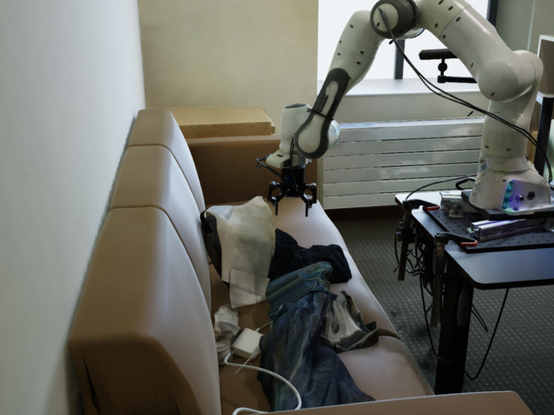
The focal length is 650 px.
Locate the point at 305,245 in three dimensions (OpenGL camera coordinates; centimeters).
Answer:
(10.2, -13.8, -232.7)

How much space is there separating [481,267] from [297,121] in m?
0.681

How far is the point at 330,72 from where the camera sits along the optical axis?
174.6 cm

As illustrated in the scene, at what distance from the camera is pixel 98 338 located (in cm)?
100.4

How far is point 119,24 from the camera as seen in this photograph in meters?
2.174

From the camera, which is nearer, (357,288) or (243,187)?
(357,288)

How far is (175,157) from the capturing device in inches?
84.49

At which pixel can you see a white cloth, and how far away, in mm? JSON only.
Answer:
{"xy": [251, 267], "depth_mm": 1899}

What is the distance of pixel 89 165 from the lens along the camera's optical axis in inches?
53.48

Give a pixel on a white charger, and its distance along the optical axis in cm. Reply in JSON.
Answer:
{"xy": [246, 349], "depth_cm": 169.9}

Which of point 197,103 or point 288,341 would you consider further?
point 197,103

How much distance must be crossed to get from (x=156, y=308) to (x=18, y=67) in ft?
1.527

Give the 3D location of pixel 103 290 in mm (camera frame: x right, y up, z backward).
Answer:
(-306, -146, -1143)

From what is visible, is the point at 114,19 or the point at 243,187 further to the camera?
the point at 243,187

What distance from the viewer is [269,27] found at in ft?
10.850

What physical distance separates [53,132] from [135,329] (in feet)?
1.100

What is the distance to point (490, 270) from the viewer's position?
1486 mm

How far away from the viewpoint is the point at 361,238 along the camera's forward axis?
137.68 inches

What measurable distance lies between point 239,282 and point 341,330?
1.116ft
